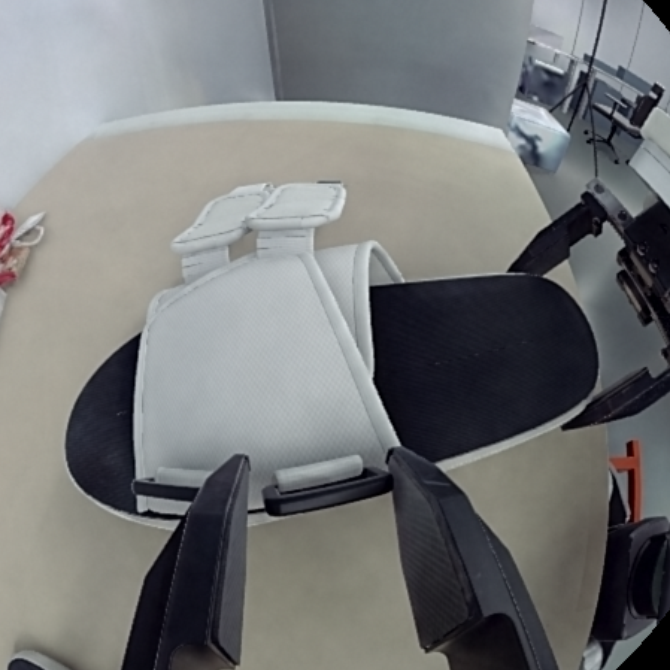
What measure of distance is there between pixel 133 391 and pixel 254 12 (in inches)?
66.43

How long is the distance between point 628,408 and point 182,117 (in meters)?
0.645

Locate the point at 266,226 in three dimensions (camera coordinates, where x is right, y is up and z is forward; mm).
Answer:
(-28, 45, 130)

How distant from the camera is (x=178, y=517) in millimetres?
103

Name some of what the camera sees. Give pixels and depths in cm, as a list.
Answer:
- white sandal (509, 343): 13.5 cm

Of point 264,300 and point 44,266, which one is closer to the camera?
point 264,300

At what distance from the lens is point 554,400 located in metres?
0.121

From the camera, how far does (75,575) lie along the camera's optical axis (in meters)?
0.125

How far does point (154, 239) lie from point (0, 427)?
229 millimetres

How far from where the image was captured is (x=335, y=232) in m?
0.276

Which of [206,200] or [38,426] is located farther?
[206,200]

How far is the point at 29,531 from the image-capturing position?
0.131 meters

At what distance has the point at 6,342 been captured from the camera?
20.5 centimetres

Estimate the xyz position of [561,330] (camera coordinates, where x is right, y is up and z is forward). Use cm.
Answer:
(11.2, 0.1, 13.7)

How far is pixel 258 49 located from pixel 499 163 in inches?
56.56

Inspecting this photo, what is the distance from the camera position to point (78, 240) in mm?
273

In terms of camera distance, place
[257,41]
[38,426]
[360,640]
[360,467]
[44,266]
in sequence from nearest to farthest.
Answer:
[360,467] → [360,640] → [38,426] → [44,266] → [257,41]

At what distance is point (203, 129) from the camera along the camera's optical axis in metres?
0.395
